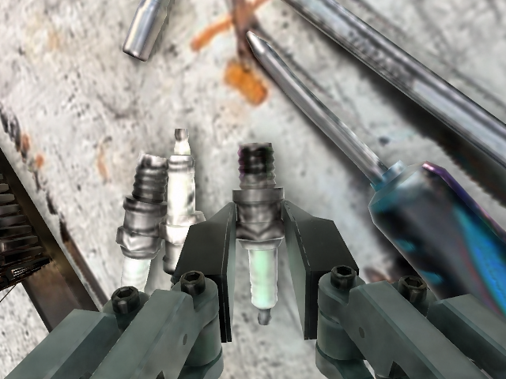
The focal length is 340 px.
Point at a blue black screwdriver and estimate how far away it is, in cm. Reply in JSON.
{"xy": [453, 257], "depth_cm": 10.3}
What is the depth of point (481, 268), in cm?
10.0
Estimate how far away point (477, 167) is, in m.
0.118
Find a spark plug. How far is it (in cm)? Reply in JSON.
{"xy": [256, 228], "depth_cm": 12.4}
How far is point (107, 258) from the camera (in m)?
0.170
